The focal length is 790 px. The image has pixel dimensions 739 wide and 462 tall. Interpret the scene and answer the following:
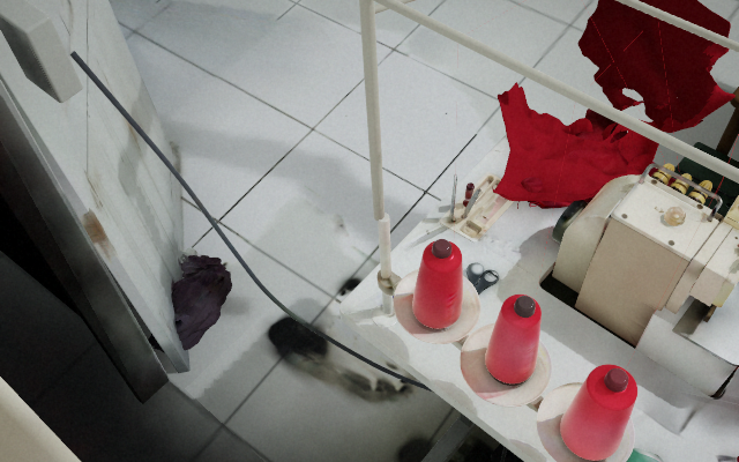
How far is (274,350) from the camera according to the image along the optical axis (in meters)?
2.087

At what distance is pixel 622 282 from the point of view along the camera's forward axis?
1.156 meters

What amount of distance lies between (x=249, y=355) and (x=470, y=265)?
3.143ft

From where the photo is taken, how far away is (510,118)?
140.3 centimetres

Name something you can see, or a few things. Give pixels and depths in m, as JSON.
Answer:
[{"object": "cream thread stand", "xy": [549, 437], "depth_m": 1.013}, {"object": "scissors", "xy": [479, 273], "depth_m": 1.291}, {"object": "cream overlock machine", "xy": [643, 278], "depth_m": 1.129}, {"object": "red thread cone", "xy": [504, 358], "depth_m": 1.002}]

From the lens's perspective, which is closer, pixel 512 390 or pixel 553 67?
pixel 512 390

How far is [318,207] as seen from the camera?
92.71 inches

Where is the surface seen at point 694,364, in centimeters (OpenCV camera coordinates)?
(47.5, 19.5, 114.9)

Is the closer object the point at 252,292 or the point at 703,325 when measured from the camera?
the point at 703,325

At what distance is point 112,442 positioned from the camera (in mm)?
1958

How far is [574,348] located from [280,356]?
1.035 metres

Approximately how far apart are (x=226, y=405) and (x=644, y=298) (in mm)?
1199

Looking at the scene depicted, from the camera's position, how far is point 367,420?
1963 mm

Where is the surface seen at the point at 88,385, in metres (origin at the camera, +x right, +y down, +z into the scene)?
(-0.733, 0.402, 2.051)

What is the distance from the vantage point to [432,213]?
54.03 inches

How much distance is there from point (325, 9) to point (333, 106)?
0.491 metres

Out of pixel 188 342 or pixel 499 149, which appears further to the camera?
pixel 188 342

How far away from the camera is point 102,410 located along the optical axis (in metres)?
2.009
